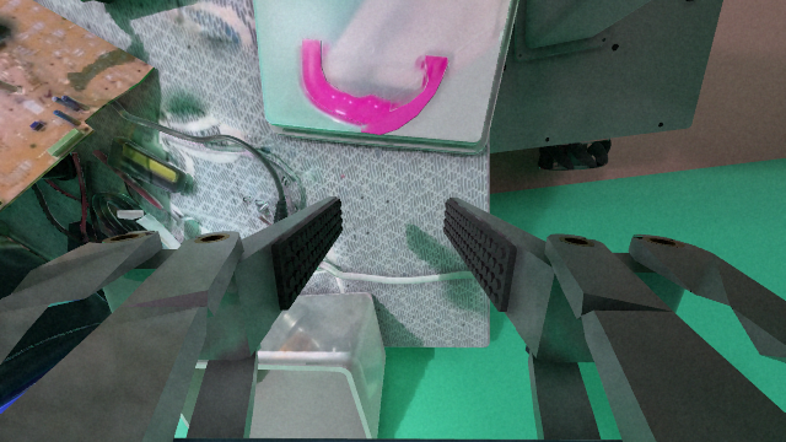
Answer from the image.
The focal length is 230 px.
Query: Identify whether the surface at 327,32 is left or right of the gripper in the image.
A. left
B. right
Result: A
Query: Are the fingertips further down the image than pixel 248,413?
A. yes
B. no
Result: B
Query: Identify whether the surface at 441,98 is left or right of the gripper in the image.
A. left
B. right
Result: B
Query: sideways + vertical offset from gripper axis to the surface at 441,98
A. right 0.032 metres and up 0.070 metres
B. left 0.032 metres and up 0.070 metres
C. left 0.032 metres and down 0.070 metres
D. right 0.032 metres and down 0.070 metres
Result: A
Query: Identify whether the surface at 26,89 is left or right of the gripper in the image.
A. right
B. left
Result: B
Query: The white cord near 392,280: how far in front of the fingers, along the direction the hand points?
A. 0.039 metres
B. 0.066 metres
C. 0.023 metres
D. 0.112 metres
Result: B
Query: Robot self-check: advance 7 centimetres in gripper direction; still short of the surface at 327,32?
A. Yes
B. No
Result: B
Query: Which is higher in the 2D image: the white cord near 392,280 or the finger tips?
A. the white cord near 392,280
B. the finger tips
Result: B
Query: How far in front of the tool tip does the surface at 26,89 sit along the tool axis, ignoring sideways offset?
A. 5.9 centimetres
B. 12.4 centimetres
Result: A
